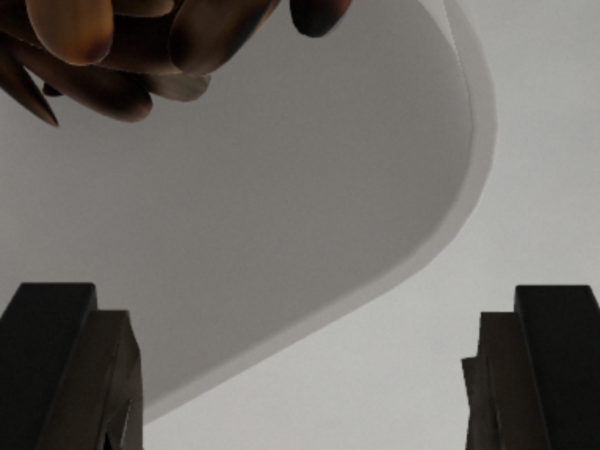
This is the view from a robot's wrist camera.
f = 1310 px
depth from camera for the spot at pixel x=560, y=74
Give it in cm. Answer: 16.4 cm or so.
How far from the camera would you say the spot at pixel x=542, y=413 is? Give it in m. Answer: 0.061 m or so.
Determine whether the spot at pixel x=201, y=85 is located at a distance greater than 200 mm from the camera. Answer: nope
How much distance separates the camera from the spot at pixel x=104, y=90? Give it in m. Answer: The depth is 0.143 m.
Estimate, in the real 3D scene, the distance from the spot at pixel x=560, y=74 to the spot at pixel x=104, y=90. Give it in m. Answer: Straight line: 0.058 m.
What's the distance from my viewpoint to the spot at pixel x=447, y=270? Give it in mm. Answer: 185 mm.
